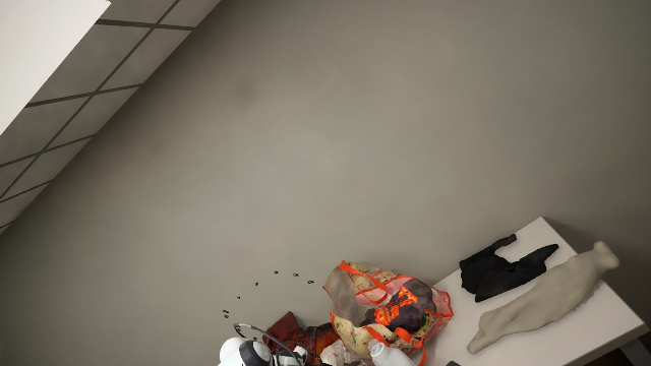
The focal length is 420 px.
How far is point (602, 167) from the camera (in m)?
1.77
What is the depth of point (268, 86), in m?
1.82
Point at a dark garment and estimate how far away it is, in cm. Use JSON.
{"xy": [405, 308], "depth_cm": 167.4}
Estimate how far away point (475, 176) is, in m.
1.84
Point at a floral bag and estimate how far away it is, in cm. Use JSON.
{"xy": [368, 285], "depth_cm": 186.3}
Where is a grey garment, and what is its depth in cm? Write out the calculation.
Position in the image: (521, 317)
Endpoints: (468, 351), (615, 254)
Apparent size = sqrt((615 - 468)^2 + (351 - 254)^2) = 176 px
Physical size: about 57.4 cm
Distance from the camera = focal length * physical size / apparent size = 420 * 57.4 / 176 = 137.0 cm
